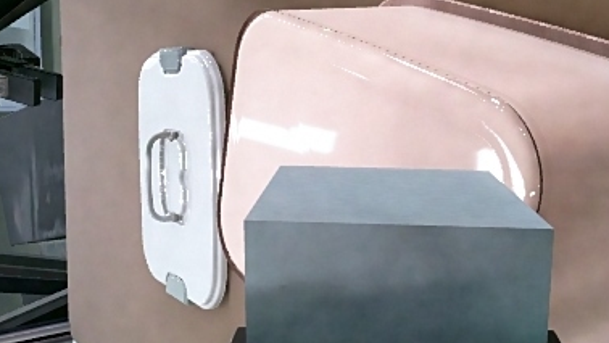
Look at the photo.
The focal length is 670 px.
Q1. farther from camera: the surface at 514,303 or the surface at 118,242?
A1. The surface at 118,242

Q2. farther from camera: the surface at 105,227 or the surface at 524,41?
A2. The surface at 105,227

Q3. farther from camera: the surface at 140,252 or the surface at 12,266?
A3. The surface at 12,266

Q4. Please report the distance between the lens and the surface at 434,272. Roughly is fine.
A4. Approx. 17 centimetres

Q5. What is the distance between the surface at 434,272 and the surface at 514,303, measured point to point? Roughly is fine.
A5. Approx. 2 centimetres

